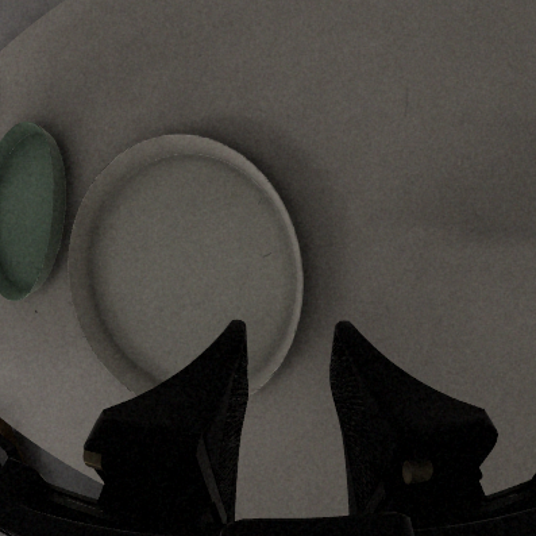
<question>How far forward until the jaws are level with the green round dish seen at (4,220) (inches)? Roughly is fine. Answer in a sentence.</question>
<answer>Ignoring sideways offset, the green round dish seen at (4,220) is ahead of the fingertips along the approach axis by 6 in.</answer>
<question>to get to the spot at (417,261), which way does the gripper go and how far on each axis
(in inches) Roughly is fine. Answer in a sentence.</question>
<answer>Relative to the gripper's fingertips, the spot at (417,261) is positioned 3 in right, 0 in up and 2 in forward.</answer>
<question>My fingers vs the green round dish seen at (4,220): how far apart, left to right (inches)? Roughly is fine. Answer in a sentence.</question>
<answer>For the fingers to line up with the green round dish seen at (4,220), the hand should shift 13 in left.</answer>
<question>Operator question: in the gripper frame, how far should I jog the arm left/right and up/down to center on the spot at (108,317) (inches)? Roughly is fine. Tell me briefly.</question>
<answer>Move the gripper 6 in left and 2 in down.</answer>
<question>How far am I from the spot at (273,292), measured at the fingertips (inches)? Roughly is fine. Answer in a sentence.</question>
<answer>Distance from the claw tips to the spot at (273,292) is estimated at 3 in.</answer>
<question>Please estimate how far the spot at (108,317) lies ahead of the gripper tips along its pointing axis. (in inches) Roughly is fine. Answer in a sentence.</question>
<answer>Only counting the approach direction, the spot at (108,317) is forward of the fingertip plane by 4 in.</answer>
